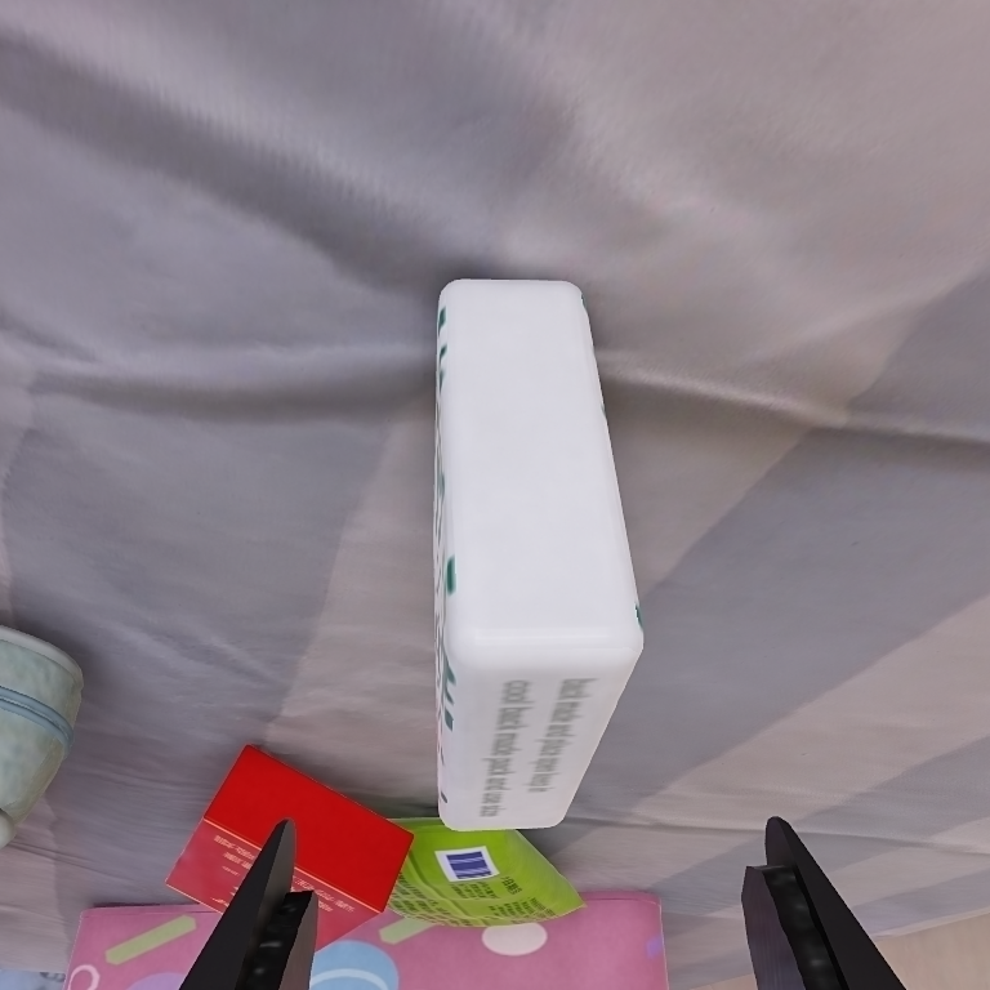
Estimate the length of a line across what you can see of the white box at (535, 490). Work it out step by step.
Actual size ≈ 6.9 cm
Endpoints: (532, 279), (542, 827)
Size in pixels = sqrt((542 - 532)^2 + (827 - 279)^2) = 548 px
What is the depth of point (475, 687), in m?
0.078
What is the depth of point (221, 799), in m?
0.218
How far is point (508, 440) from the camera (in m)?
0.087
